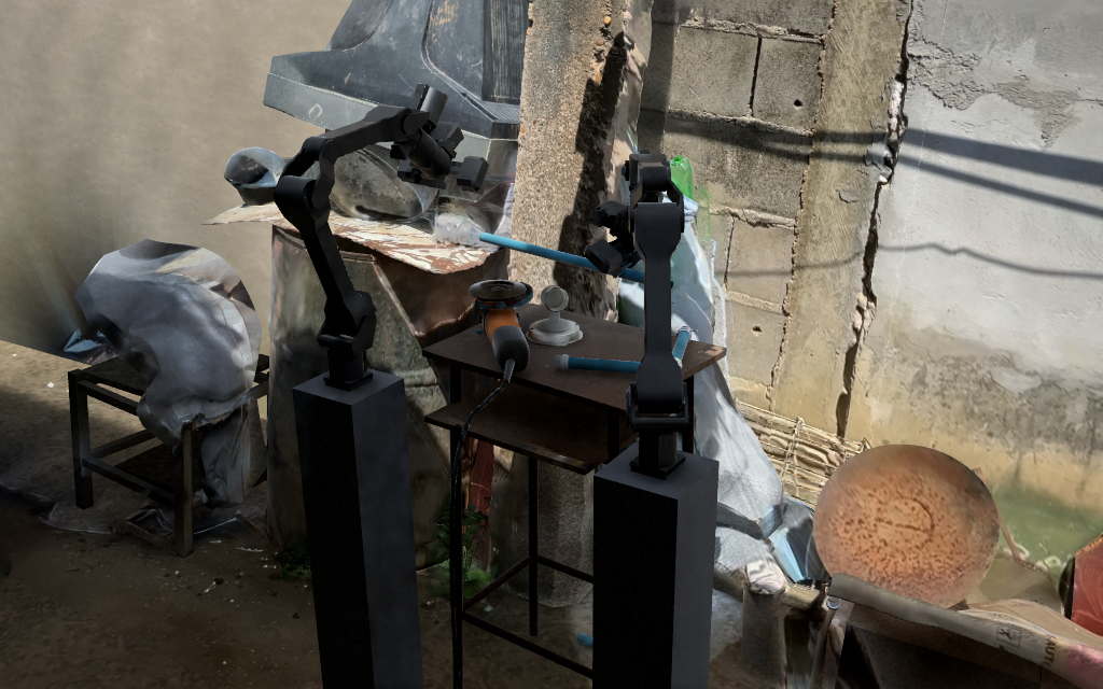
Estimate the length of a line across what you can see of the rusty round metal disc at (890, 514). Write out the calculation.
Physical size ≈ 38.5 cm
Endpoints: (818, 495), (997, 544)
Apparent size = √((997 - 818)² + (544 - 495)²) = 186 px
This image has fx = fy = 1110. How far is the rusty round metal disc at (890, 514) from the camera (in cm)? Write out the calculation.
Distance = focal length · physical size / apparent size = 1110 · 38.5 / 186 = 229.8 cm
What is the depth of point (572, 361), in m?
2.014
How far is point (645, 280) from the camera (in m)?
1.663
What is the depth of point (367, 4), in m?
2.520
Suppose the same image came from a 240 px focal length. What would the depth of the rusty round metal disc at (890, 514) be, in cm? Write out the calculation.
Distance = focal length · physical size / apparent size = 240 · 38.5 / 186 = 49.7 cm
